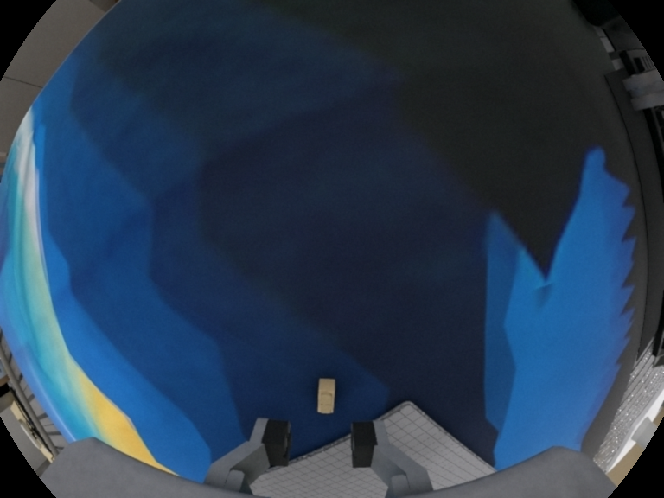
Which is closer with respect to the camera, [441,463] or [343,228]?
[343,228]

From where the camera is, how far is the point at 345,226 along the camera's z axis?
0.107 meters

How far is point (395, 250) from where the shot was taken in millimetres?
108

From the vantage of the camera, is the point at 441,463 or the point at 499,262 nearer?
the point at 499,262

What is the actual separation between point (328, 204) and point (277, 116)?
0.046 metres

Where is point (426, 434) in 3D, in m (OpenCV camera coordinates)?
(0.059, 0.115, 0.122)

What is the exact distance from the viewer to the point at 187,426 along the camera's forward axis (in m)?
0.131

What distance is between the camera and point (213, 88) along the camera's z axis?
97 mm

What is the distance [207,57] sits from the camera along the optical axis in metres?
0.094

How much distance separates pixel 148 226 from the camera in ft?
0.357

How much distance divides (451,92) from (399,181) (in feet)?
0.175

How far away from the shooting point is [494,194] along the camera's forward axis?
10.3 cm

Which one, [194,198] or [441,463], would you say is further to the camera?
[441,463]

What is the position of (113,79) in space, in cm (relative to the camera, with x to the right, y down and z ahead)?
(-13.7, -10.6, 9.3)

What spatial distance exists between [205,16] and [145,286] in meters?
0.156

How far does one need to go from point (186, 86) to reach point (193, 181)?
0.052m

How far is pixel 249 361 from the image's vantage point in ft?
0.390
